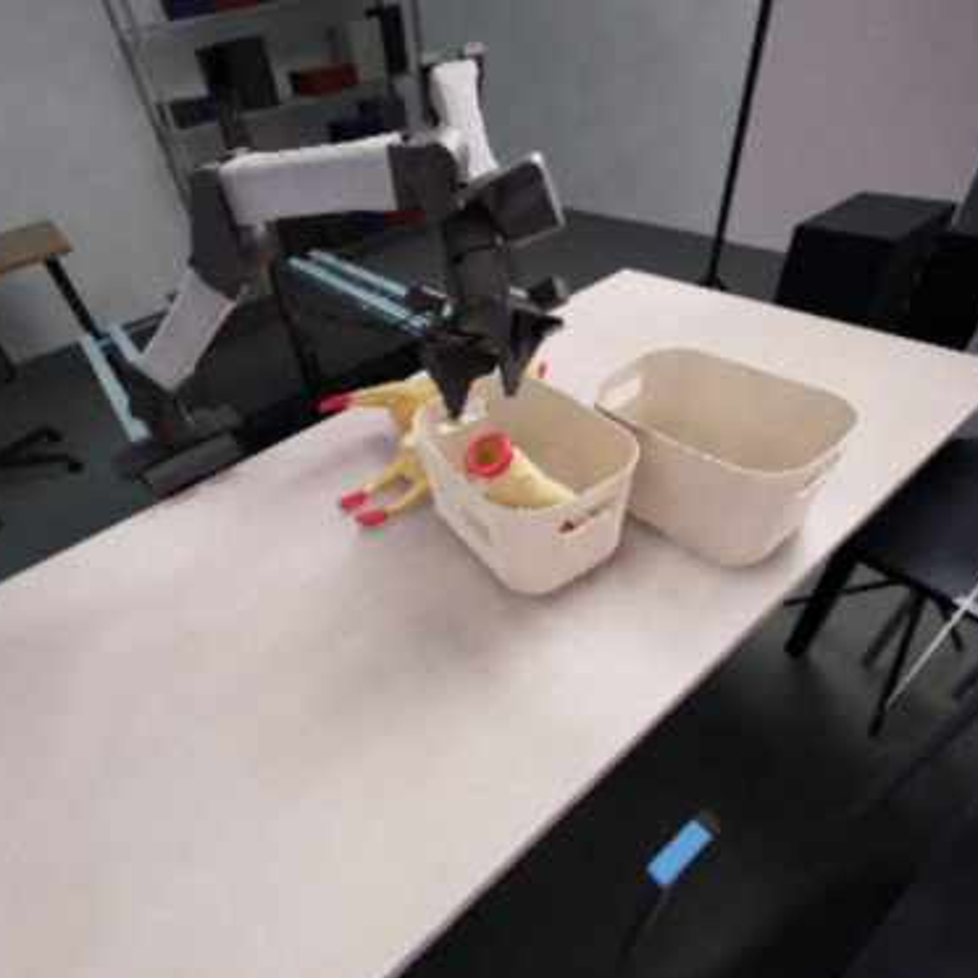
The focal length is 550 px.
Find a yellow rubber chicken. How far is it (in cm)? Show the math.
Pixel: (535, 487)
Endpoints: (473, 444), (544, 507)
Size in pixels = sqrt((544 - 473)^2 + (507 - 444)^2) = 95 px
True size ≈ 9.2 cm
Depth = focal length * true size / size in pixels = 550 * 9.2 / 95 = 53.3 cm
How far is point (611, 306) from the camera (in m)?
1.126
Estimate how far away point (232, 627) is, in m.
0.657
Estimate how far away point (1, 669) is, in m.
0.662
